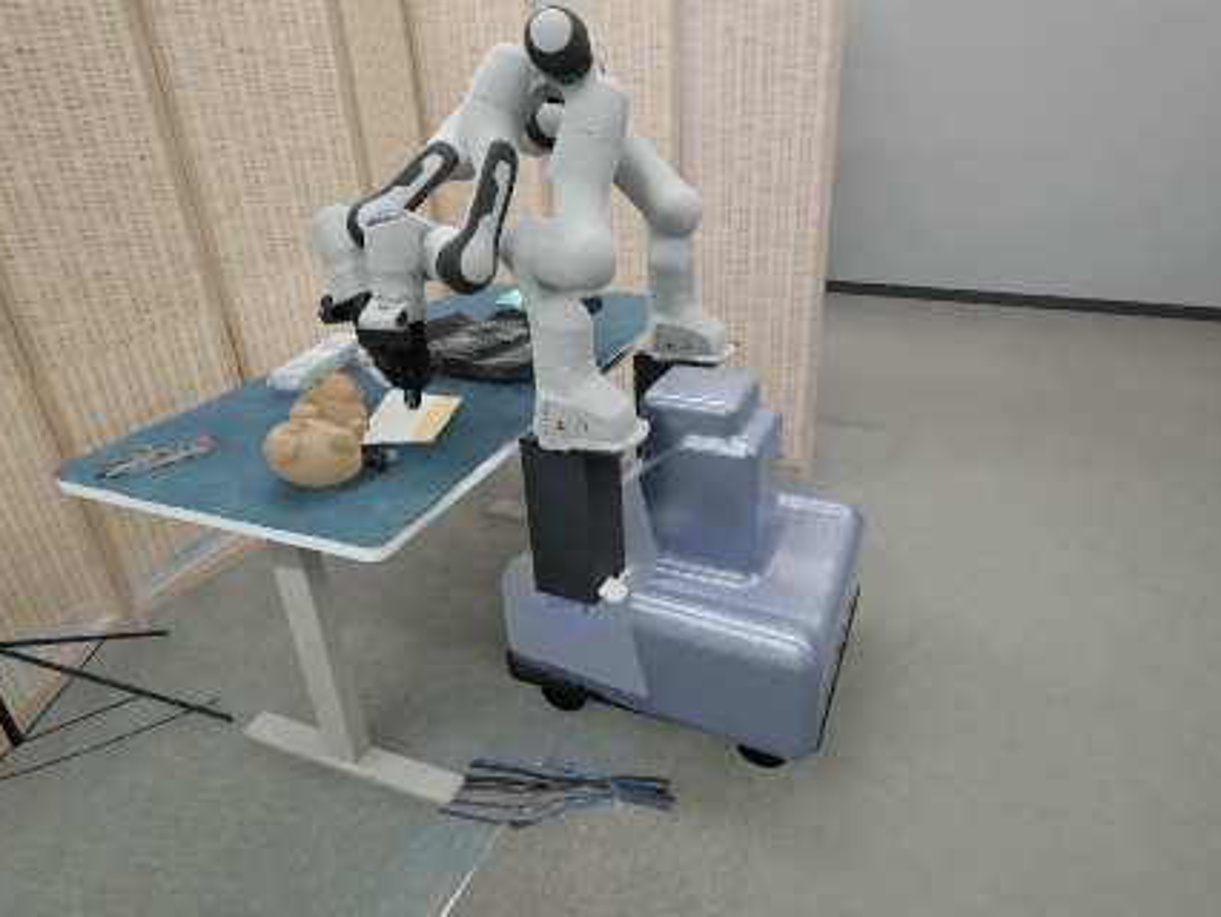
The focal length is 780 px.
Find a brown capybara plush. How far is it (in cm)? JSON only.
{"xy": [319, 451], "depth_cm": 126.7}
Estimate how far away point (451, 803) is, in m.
1.63
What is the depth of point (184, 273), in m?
2.06
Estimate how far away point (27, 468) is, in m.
1.80
